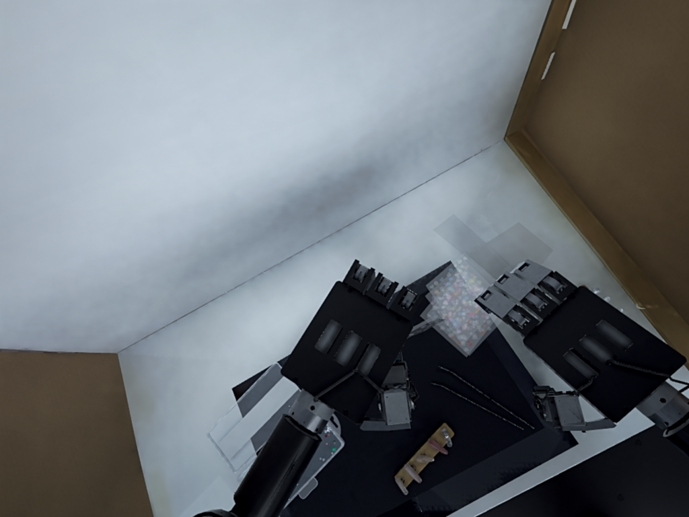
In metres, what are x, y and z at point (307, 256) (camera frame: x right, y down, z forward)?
(-0.071, -0.005, 0.690)

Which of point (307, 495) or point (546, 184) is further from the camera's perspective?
point (546, 184)

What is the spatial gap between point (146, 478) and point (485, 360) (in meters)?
0.617

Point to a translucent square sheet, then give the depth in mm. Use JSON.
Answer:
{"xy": [517, 252], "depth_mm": 619}

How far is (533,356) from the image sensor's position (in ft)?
1.866

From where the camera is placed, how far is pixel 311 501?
1.853ft

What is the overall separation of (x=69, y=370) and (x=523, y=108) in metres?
0.885

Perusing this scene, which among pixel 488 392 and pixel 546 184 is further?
pixel 546 184

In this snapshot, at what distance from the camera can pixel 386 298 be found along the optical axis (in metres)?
0.400

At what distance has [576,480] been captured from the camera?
797 mm

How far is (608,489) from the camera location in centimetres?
78.2

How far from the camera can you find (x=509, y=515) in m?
0.800

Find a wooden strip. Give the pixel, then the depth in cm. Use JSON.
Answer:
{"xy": [438, 443], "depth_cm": 53.1}

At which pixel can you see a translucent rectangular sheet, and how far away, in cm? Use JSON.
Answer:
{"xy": [470, 240], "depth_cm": 64.0}

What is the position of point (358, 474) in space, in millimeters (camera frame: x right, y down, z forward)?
(23, 342, 564)

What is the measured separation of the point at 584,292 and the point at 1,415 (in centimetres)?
76.5

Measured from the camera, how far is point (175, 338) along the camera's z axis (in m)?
0.689

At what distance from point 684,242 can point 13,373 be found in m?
0.941

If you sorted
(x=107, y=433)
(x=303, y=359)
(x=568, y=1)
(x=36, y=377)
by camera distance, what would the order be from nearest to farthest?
(x=303, y=359)
(x=568, y=1)
(x=36, y=377)
(x=107, y=433)

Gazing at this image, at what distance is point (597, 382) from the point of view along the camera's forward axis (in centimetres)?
40.0
